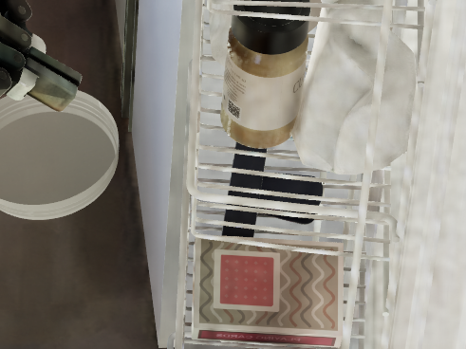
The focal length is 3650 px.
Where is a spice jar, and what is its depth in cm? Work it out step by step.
Location: (246, 109)
Opposite edges: (223, 85), (302, 93)
Apparent span = sqrt((302 - 223)**2 + (93 - 85)**2) = 79 px
True span ~ 4.6 cm
Distance from the camera = focal length * true span / apparent span = 3650 * 4.6 / 79 = 212.5 cm
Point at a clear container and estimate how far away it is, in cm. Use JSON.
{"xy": [8, 153], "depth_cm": 218.1}
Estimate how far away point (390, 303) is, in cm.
204.5
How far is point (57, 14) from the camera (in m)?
3.869
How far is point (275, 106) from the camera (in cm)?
208.6
